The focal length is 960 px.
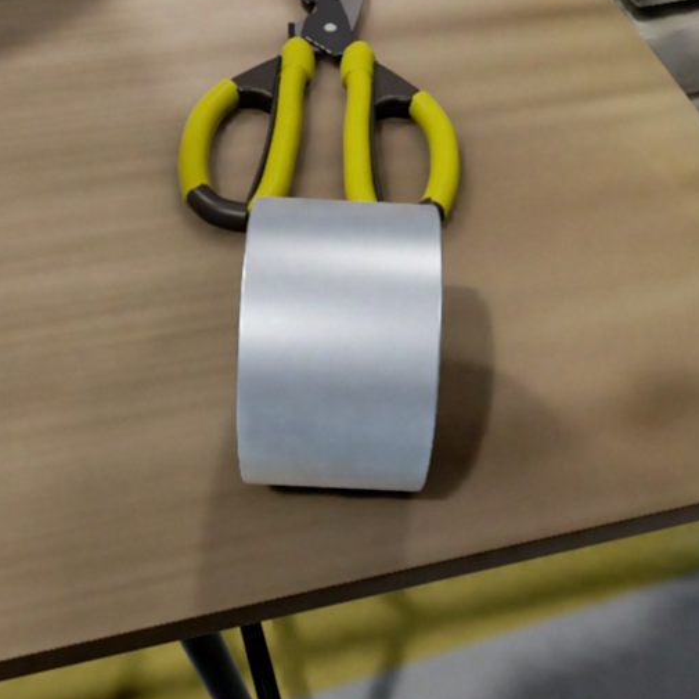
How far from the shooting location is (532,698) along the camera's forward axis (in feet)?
3.338

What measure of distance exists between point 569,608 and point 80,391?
0.894 m

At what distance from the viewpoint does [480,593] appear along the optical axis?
1.093m

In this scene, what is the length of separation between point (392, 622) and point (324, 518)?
0.827m

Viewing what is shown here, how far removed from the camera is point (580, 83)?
0.426m

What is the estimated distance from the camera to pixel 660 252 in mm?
360

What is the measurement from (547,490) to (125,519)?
127 mm

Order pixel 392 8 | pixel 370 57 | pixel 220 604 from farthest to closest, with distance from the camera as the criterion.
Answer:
pixel 392 8, pixel 370 57, pixel 220 604

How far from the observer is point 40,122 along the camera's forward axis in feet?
1.290

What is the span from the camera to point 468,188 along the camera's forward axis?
379mm

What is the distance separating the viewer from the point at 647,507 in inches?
11.38

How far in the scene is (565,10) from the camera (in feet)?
1.517

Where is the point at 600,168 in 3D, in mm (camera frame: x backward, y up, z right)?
(-390, 72, 100)

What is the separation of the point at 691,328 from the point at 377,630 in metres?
0.796

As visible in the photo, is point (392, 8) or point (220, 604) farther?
point (392, 8)

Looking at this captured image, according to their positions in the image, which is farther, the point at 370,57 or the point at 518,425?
the point at 370,57

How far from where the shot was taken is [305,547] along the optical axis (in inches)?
10.84

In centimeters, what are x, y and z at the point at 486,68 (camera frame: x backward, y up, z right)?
(-43.0, 12.3, 6.0)

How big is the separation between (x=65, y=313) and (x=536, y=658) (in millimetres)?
856

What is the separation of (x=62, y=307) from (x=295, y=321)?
0.130m

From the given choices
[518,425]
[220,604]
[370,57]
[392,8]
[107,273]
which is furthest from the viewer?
[392,8]

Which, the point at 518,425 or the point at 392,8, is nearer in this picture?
the point at 518,425

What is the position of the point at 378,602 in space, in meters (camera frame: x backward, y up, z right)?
(-1.080, -0.288, 0.033)
